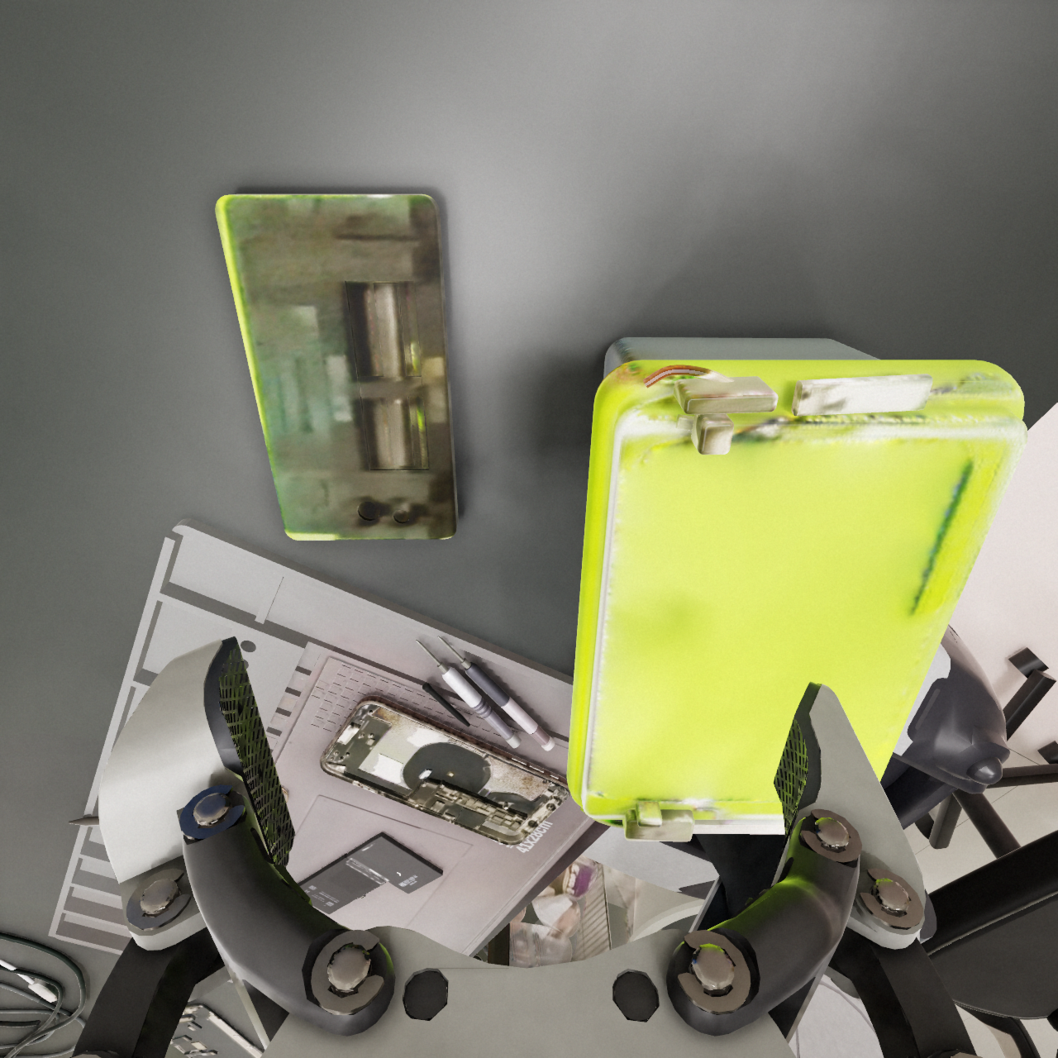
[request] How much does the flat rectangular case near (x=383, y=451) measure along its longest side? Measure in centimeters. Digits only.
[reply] 13.9
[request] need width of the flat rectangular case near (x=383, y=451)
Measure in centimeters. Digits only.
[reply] 7.9
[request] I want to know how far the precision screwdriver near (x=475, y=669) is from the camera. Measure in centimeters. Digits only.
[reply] 33.0
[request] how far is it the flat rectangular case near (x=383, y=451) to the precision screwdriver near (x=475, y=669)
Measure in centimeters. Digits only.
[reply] 12.8
